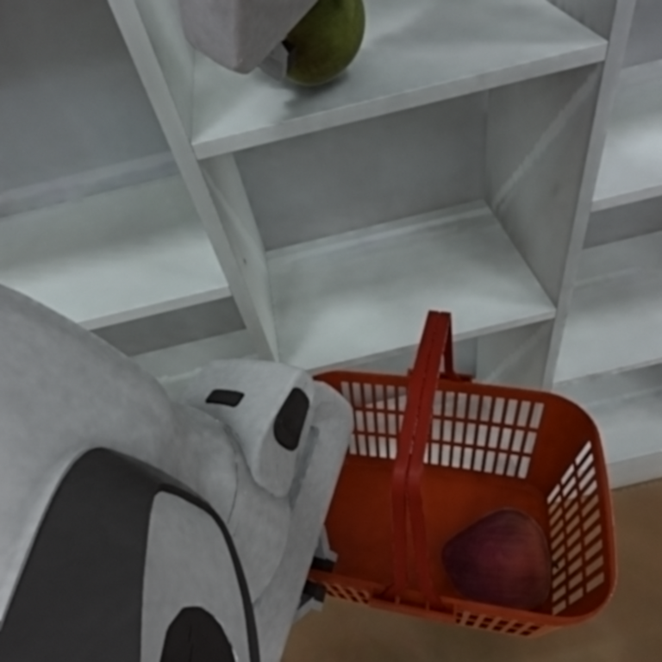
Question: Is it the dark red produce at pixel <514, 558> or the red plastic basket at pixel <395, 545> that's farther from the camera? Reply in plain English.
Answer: The dark red produce, it's more distant.

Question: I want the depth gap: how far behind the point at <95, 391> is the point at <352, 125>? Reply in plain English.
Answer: Just about 40.5 centimetres.

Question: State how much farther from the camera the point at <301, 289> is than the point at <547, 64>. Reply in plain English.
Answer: Around 25.0 centimetres deeper.

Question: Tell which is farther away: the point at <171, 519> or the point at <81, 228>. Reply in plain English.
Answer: The point at <81, 228> is the more distant one.

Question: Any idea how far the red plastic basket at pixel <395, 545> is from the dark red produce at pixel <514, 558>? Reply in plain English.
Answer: Estimated: 12.7 centimetres.

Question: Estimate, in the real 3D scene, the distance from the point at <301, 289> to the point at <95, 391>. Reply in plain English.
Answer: approx 43.0 centimetres

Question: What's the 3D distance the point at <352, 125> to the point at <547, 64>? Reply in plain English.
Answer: They're about 26.3 centimetres apart.

